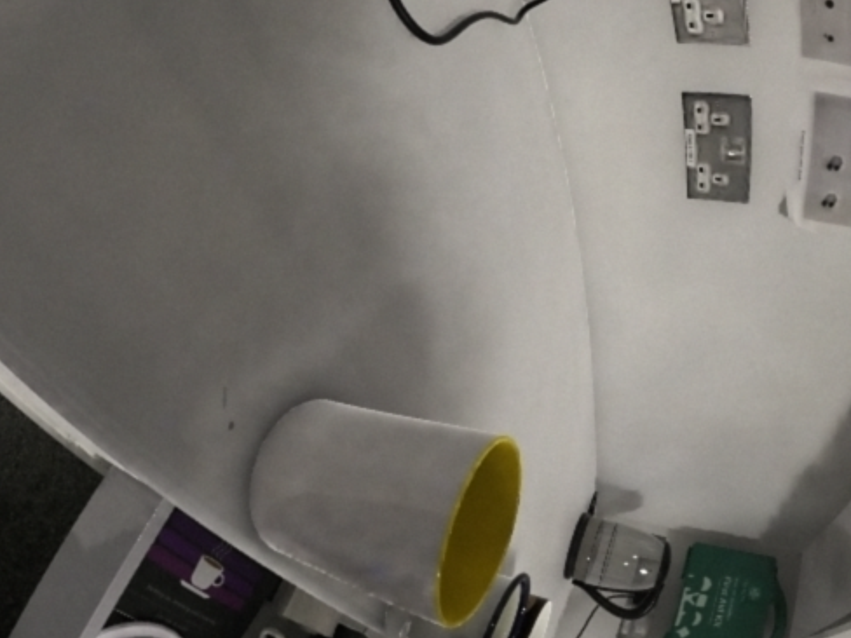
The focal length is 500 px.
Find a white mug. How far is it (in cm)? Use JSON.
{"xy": [417, 551], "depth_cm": 16.1}
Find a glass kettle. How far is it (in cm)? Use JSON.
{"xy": [635, 565], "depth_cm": 90.8}
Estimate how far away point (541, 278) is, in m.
0.520
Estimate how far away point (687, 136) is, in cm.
44.1
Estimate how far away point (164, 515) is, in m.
0.322
